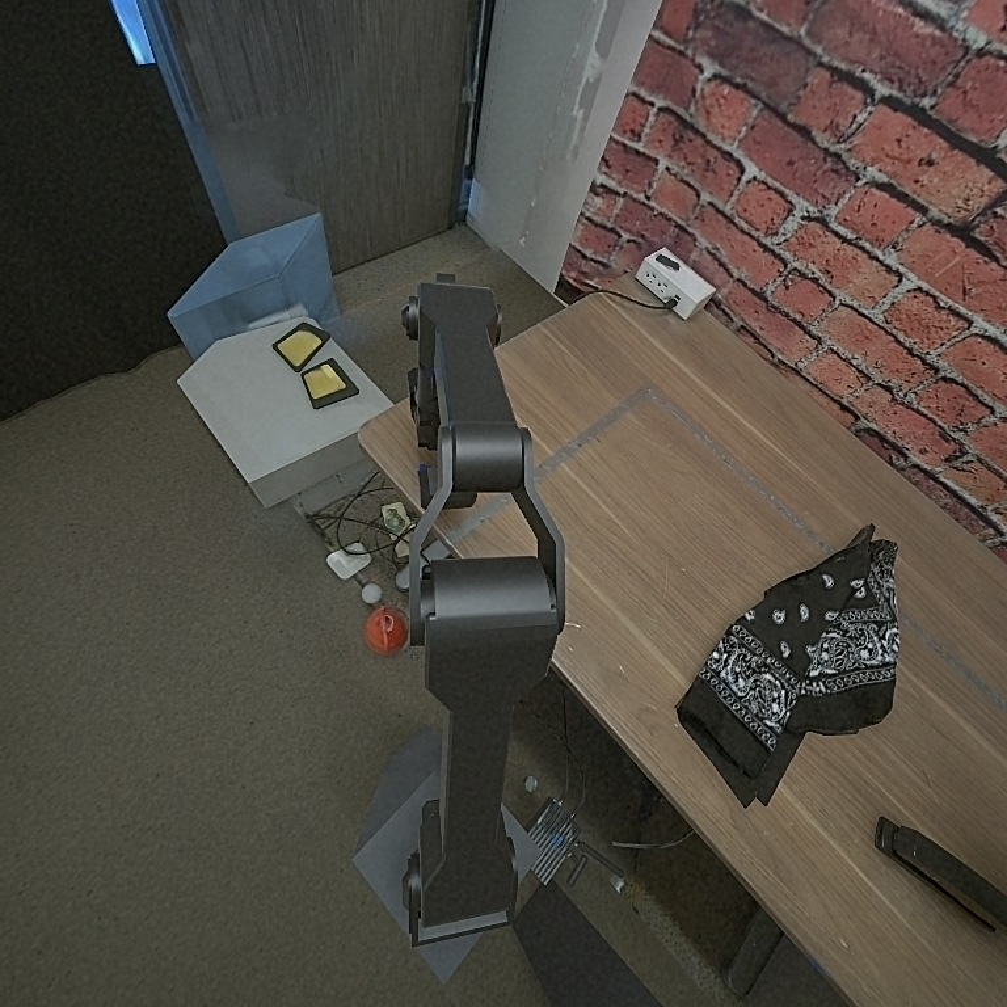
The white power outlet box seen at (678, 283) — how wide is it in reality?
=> 8.3cm wide.
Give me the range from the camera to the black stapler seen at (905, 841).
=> That's 52.5cm.
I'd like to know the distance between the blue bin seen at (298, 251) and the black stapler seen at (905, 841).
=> I get 197.8cm.
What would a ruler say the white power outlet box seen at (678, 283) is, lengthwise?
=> 15.1cm or so.
